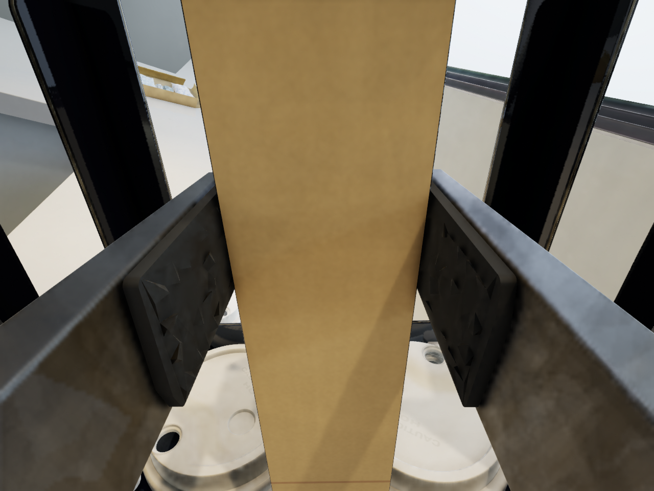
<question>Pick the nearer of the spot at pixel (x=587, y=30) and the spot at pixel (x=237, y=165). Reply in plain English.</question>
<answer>I'd say the spot at pixel (x=237, y=165).</answer>
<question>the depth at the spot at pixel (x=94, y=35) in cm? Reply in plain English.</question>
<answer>Maybe 13.5 cm.</answer>
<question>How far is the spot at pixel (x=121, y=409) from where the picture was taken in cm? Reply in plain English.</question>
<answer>Close to 3.9 cm.</answer>
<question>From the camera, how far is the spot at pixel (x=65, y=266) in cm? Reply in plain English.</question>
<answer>It's roughly 33.2 cm from the lens.</answer>
